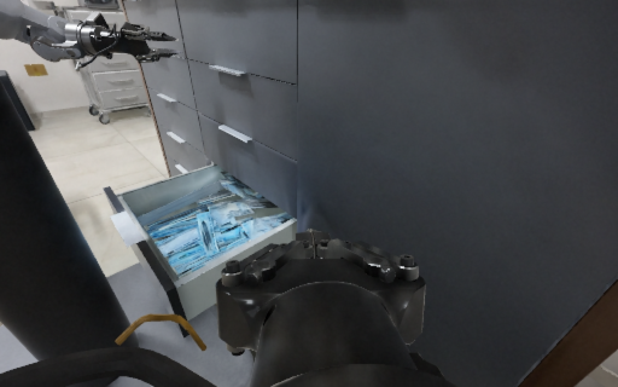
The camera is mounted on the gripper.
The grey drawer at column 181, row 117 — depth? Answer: approximately 102.0 cm
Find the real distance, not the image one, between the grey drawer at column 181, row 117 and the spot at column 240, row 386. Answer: approximately 89.4 cm
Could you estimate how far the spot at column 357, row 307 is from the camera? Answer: approximately 7.9 cm
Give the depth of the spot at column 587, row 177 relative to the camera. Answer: approximately 26.7 cm
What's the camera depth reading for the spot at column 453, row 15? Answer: approximately 29.9 cm
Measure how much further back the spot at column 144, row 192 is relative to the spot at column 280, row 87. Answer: approximately 29.5 cm
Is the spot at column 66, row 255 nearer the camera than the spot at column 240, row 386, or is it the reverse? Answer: the spot at column 66, row 255
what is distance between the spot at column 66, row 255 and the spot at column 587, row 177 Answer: approximately 64.1 cm
